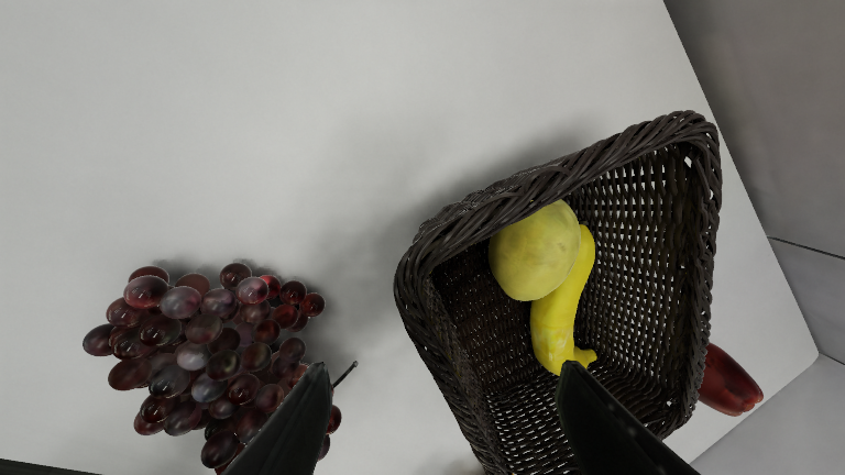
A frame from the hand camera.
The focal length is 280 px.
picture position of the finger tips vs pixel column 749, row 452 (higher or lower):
higher
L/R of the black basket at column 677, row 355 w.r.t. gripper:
right
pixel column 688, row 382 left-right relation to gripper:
right
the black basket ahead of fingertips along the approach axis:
9 cm
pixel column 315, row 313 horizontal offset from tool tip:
left: 9 cm
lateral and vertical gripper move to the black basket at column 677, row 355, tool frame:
right: 20 cm; down: 10 cm
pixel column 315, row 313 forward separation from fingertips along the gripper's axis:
10 cm
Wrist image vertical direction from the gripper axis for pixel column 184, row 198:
up
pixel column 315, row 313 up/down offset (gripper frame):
down: 6 cm
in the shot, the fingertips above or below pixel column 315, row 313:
below
